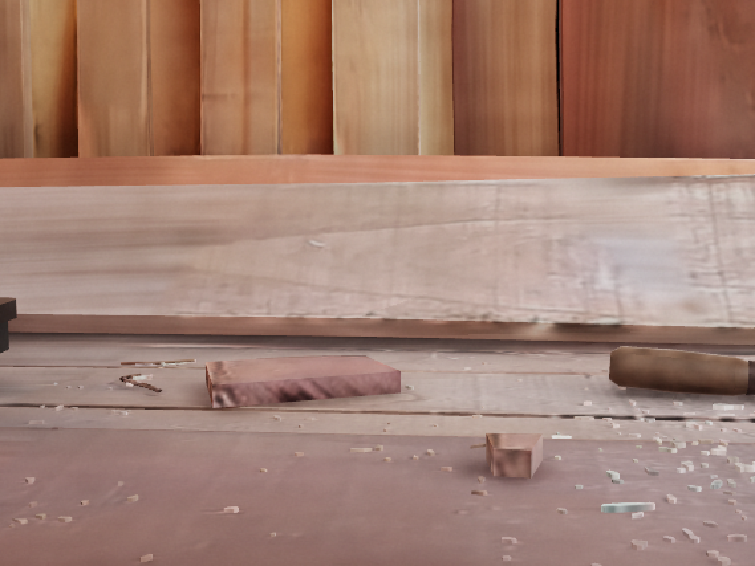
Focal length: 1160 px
Do you know how wide the small reddish wood block at [520, 448] is in inches? Return JSON. Answer: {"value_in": 0.8}
Between the small reddish wood block at [520, 448] and the reddish wood offcut at [281, 371], which is at greater depth? Return JSON. Answer: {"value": "reddish wood offcut"}
